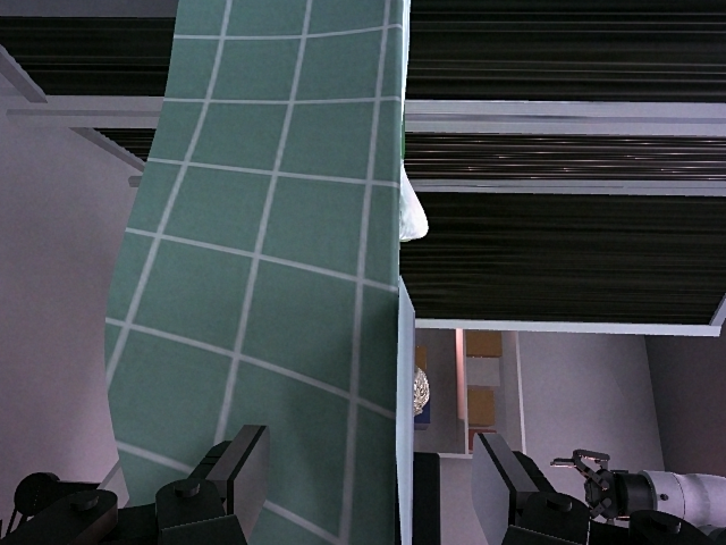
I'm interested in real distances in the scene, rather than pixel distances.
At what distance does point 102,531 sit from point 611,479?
102.1 cm

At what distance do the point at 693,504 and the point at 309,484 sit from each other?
3.214 ft

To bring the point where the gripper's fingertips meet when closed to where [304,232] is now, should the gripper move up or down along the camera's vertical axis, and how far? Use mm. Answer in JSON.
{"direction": "up", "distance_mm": 72}

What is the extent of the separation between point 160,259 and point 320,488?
0.341ft

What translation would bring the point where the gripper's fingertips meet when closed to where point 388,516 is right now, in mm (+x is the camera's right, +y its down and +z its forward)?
(6, 23, 15)

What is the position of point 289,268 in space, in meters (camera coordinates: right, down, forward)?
(-0.029, -0.002, 0.198)

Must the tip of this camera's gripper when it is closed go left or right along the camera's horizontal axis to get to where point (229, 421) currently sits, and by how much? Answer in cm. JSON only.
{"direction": "left", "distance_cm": 4.8}

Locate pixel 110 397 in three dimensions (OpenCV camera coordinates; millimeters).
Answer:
(-86, 43, 171)

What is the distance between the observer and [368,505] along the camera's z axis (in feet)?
0.535

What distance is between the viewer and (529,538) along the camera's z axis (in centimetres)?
8.3

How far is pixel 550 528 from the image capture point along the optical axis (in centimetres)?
9.5

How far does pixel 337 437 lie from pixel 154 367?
69 mm

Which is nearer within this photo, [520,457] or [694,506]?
[520,457]

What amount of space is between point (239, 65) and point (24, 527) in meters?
0.203

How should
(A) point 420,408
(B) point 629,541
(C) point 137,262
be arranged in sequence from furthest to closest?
(A) point 420,408
(C) point 137,262
(B) point 629,541

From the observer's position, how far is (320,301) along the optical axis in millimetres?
193

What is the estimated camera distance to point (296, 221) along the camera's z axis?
0.206m

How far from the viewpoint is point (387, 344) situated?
185mm

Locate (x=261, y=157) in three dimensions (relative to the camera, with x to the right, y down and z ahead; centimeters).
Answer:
(-4.4, -5.0, 21.7)

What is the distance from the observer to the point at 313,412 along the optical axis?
17.5 centimetres

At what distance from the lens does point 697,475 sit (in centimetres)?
91.1

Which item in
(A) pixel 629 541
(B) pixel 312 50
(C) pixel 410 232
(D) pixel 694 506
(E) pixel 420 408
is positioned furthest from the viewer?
(D) pixel 694 506

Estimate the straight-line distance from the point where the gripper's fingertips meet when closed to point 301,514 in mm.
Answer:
35

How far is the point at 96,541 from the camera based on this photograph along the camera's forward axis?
3.68 inches

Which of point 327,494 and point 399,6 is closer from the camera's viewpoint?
point 327,494

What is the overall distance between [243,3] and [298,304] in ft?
0.519
